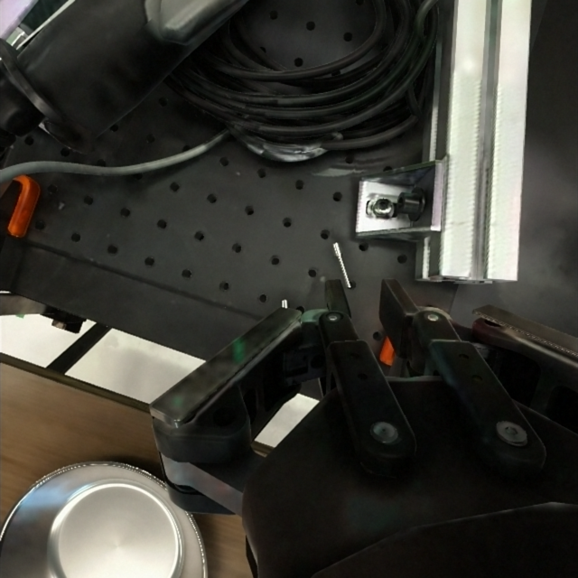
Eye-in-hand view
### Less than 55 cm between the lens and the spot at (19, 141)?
Yes

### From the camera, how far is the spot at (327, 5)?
The spot at (327, 5) sits about 22.3 cm away.

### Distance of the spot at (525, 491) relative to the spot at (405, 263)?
It's about 16.3 cm.

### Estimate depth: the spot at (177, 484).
8.5 cm from the camera.

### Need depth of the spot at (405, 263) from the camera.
Approximately 21.5 cm.

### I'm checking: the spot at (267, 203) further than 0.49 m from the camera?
No

